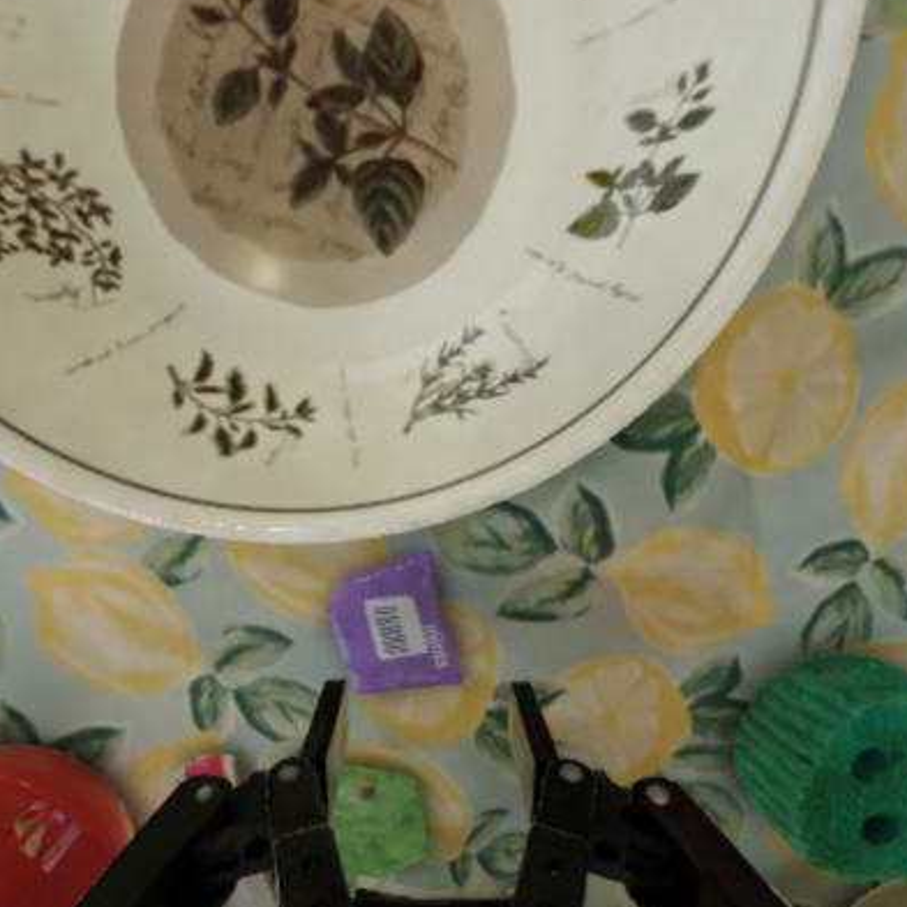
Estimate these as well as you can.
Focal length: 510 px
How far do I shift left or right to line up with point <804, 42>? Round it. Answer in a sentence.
Compared with the fingertips, point <804, 42> sits off to the side by 11 centimetres to the right.
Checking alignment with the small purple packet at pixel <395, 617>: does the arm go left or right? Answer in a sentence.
The side of the gripper that the small purple packet at pixel <395, 617> is on is the left.
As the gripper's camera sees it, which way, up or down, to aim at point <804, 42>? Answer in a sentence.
In my own camera frame, to point at point <804, 42> I have to go up.
